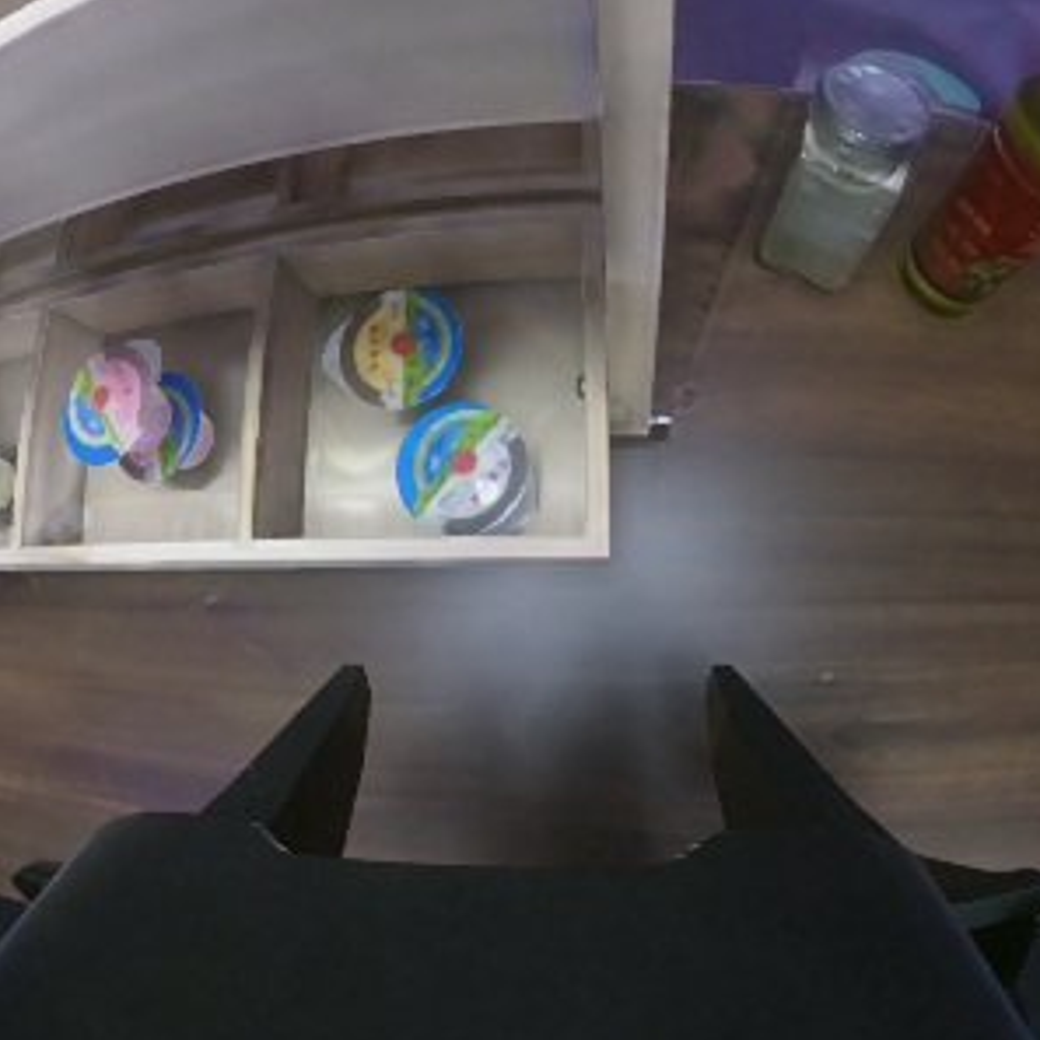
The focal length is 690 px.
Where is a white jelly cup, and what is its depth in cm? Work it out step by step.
Pixel: (484, 491)
Endpoints: (396, 469), (528, 469)
Size in pixels = 528 − 396 = 132 px
Physical size ≈ 4.9 cm
Depth = focal length × physical size ÷ size in pixels = 690 × 4.9 ÷ 132 = 25.6 cm
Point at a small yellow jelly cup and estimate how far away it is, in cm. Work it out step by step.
Pixel: (386, 348)
Endpoints: (353, 395), (444, 305)
Size in pixels = √((444 − 353)² + (395 − 305)²) = 128 px
Physical size ≈ 4.9 cm
Depth = focal length × physical size ÷ size in pixels = 690 × 4.9 ÷ 128 = 26.4 cm
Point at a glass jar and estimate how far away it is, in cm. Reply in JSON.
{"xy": [807, 218], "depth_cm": 22.9}
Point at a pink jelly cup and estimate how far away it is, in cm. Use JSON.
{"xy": [187, 425], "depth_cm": 26.0}
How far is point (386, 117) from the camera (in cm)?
9.5
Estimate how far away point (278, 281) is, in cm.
24.9
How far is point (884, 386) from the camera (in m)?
0.272
